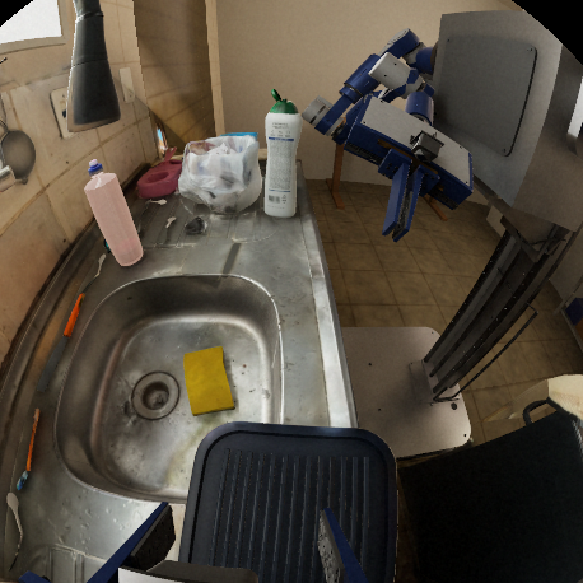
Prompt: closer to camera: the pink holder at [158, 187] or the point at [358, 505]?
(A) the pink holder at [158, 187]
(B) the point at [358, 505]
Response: B

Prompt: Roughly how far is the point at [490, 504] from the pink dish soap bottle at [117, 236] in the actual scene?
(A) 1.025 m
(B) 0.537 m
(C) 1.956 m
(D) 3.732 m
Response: A

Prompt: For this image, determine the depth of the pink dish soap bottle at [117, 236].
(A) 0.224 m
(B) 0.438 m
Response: B

